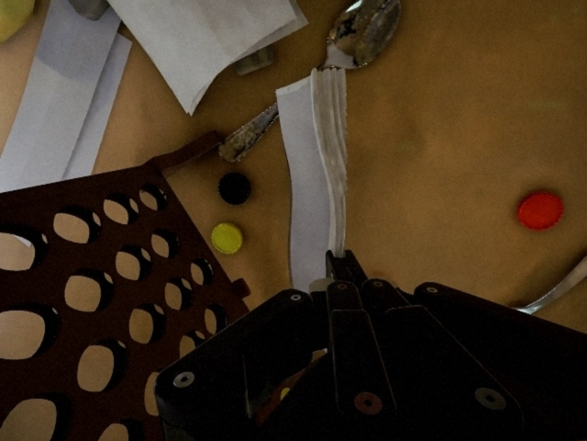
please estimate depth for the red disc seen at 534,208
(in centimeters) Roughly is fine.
26
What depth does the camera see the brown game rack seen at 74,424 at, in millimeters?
140
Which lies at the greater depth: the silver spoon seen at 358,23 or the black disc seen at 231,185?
black disc
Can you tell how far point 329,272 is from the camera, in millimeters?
155
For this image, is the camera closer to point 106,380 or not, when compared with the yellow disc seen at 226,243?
no
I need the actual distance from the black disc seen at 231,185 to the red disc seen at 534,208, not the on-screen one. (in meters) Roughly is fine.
0.26
